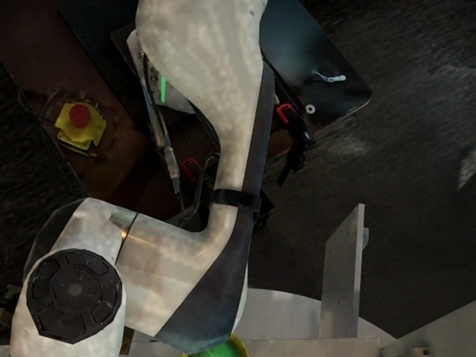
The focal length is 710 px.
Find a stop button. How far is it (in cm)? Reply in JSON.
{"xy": [83, 121], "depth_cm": 127.5}
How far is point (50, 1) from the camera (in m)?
1.46
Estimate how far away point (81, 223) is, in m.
0.58
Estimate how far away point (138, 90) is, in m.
1.39
